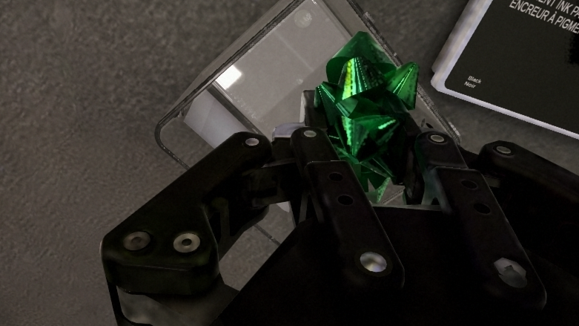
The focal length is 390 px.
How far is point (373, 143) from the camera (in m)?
0.14
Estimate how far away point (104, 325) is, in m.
0.34
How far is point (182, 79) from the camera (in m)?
0.24
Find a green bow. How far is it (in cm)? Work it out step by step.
Location: (351, 82)
Edges: (314, 103), (403, 126)
Span in pixels = √((403 − 314)² + (126 − 103)²) = 92 px
Actual span ≈ 3.2 cm
Depth = focal length × actual span / span in pixels = 390 × 3.2 / 92 = 13.6 cm
